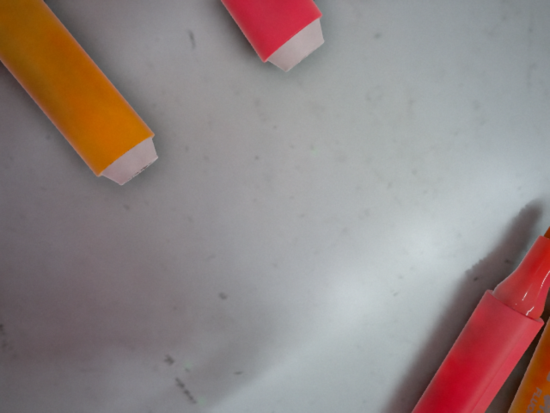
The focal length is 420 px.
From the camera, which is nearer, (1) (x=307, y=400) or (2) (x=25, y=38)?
(2) (x=25, y=38)

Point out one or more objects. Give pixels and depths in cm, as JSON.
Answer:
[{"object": "pinkish-red pen", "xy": [492, 330], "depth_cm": 10.8}]

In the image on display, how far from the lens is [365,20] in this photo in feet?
0.331

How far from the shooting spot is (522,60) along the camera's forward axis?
10.5 cm

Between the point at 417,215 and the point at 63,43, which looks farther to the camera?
the point at 417,215

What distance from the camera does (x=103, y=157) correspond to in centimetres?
9.0

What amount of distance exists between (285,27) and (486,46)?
54mm

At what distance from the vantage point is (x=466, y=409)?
11.1cm

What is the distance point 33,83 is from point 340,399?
117mm

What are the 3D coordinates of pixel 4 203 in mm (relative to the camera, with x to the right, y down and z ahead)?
(-70, -1, 109)

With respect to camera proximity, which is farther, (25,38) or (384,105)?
(384,105)

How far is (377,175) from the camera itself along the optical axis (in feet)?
0.362

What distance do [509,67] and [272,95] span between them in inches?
2.36

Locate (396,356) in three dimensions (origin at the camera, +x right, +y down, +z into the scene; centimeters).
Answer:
(3.6, 4.4, 12.4)

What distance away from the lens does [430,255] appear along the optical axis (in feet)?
0.382

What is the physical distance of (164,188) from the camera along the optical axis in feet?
0.358

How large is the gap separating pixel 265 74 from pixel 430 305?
79mm

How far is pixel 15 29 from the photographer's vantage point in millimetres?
84
